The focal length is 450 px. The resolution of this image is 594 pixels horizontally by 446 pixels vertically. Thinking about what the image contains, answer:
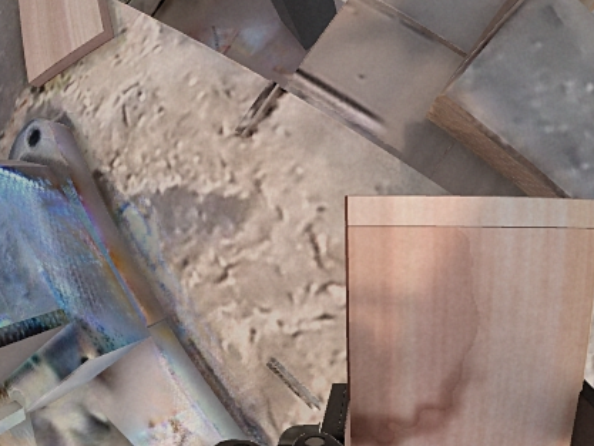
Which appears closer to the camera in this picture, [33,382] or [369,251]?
[369,251]

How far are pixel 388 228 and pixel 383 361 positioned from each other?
0.040 m

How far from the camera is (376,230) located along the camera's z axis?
0.415ft

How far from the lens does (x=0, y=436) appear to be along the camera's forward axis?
0.214 metres

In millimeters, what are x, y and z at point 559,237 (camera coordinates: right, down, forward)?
(77, 3, 117)

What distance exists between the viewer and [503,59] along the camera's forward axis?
0.185 meters

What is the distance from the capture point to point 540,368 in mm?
120

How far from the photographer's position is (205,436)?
24.5 centimetres

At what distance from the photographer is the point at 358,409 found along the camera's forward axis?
0.132 metres

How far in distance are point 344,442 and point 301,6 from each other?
3.193 feet

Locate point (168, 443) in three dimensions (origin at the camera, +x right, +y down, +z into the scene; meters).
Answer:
(-0.084, 0.135, 0.250)

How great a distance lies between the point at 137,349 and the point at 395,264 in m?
0.188

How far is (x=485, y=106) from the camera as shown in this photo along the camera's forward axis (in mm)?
186

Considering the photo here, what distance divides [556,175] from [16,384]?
30.2 cm

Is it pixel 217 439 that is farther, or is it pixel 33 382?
pixel 217 439

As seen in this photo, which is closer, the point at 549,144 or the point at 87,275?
the point at 549,144

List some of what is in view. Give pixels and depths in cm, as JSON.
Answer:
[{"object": "wooden block", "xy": [386, 211], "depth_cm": 12.6}]

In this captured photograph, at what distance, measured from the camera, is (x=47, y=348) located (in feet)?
0.665
